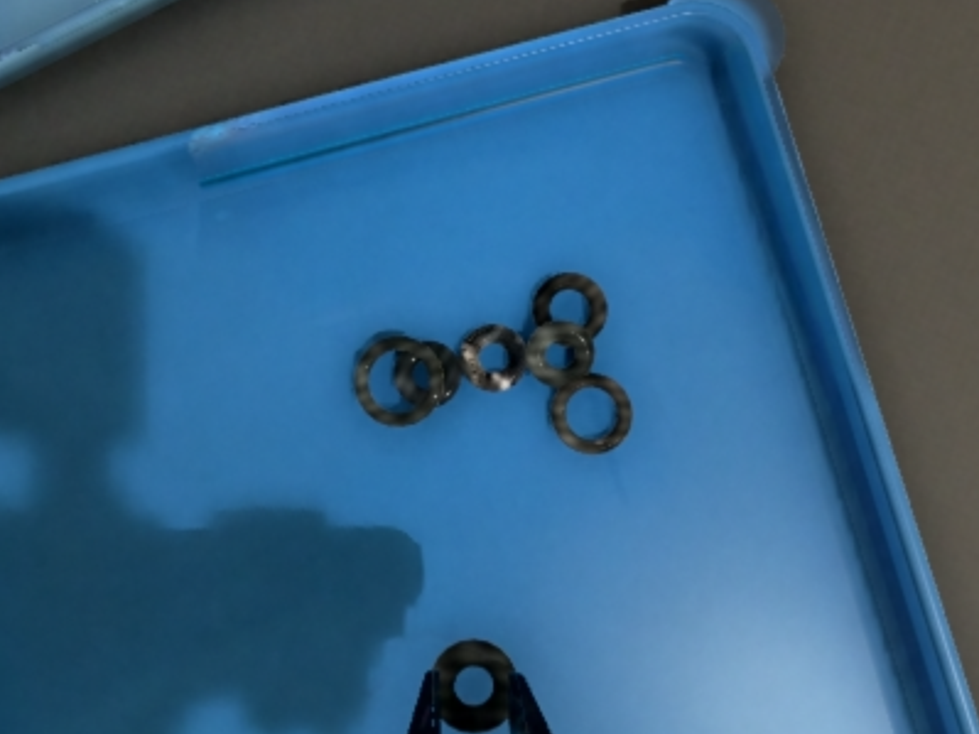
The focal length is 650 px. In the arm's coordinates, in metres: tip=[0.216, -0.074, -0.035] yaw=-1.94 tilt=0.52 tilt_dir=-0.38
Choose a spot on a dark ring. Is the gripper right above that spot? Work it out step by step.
Dark ring: pixel (592, 445)
Where the gripper would land: (464, 620)
Offset right in the image ≈ 0.026 m
Offset up in the image ≈ 0.037 m
Image right, in the arm's axes = (cos(yaw), sin(yaw)) = (cos(-1.94), sin(-1.94)) = (-0.361, -0.933)
Image up, in the arm's axes = (-sin(yaw), cos(yaw)) = (0.933, -0.361)
Move = offset right × image right + offset up × image up = 0.026 × (-0.361, -0.933) + 0.037 × (0.933, -0.361) = (0.025, -0.038) m
New position = tip + move = (0.216, -0.074) + (0.025, -0.038) = (0.241, -0.112) m
Length of the move = √(0.025² + (-0.038)²) = 0.045 m
Lined up (within 0.02 m)? 0.045 ≥ 0.02, so no
